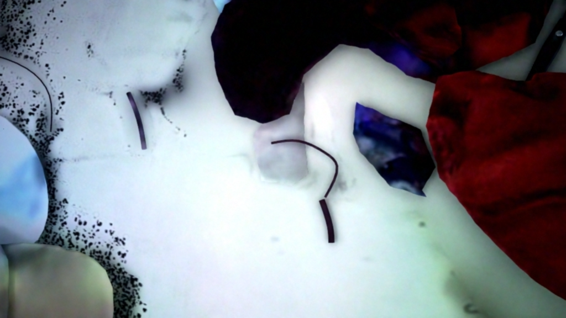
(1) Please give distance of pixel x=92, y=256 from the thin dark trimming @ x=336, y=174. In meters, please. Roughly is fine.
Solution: The distance is about 0.44 metres.
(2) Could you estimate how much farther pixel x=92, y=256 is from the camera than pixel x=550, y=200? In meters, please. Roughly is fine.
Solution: It's 0.26 metres farther away.
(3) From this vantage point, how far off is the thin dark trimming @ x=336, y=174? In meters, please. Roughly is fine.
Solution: Maybe 0.69 metres.
